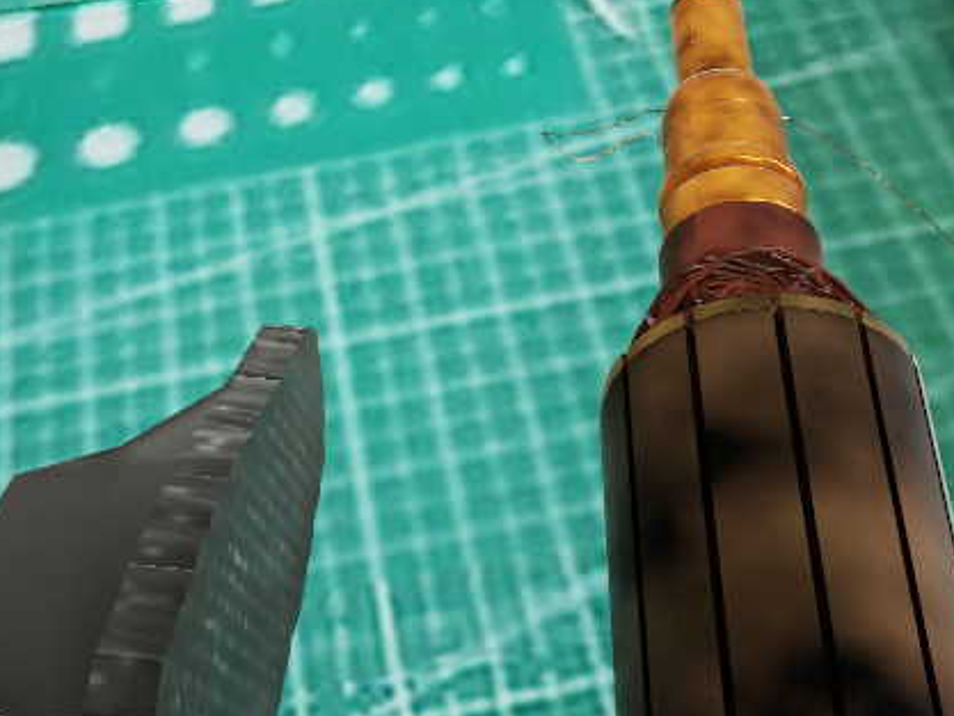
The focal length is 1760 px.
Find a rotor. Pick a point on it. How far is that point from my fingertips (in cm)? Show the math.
Where the fingertips would meet: at (674, 363), depth ~ 13.8 cm
Rotor: at (804, 511), depth ~ 15.0 cm
Ahead = object depth - fingertip depth = 15.0 - 13.8 = 1.2 cm
Right of the fingertips ~ 1.3 cm
Down from the fingertips ~ 1.4 cm
Distance = sqrt(ahead**2 + right**2 + down**2) = sqrt(1.2**2 + 1.3**2 + 1.4**2) = 2.3 cm
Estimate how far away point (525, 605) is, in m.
0.182
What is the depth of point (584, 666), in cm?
17.7
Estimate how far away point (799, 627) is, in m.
0.141
